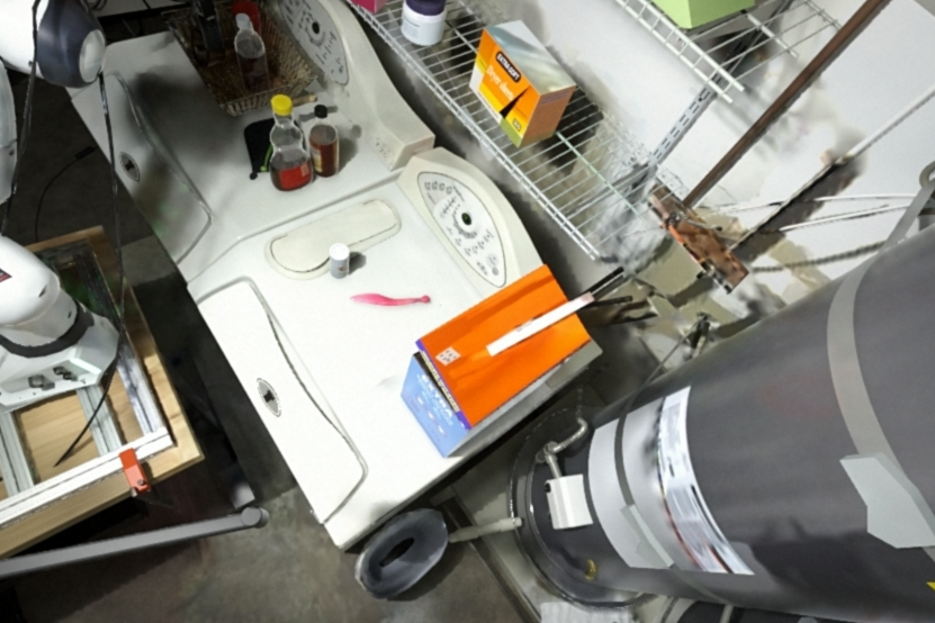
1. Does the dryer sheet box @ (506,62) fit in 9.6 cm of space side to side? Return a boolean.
False
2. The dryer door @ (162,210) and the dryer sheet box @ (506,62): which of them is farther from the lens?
The dryer door
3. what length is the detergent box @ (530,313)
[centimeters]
38.4 cm
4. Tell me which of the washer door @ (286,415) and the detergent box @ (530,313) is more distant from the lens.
The washer door
